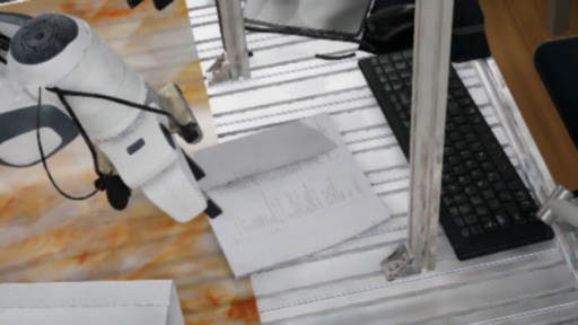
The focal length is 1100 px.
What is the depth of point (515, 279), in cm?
131.4
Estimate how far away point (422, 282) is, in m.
1.320
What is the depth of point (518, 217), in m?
1.353
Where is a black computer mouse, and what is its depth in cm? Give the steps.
Position in the image: (378, 24)
Opposite edges: (389, 6), (389, 41)
Size in pixels = 41 - 6 = 35 px
True size ≈ 5.2 cm
Depth = focal length × true size / size in pixels = 1100 × 5.2 / 35 = 163.4 cm
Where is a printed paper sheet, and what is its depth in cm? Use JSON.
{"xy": [312, 198], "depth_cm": 141.6}
